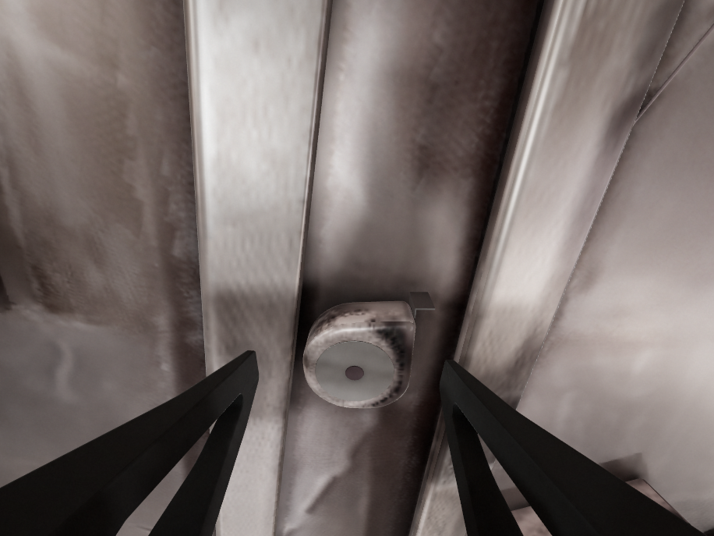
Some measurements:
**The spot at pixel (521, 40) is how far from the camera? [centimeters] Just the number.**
8.1

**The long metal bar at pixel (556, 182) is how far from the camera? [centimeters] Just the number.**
8.6

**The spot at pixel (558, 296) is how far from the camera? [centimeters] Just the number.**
10.5

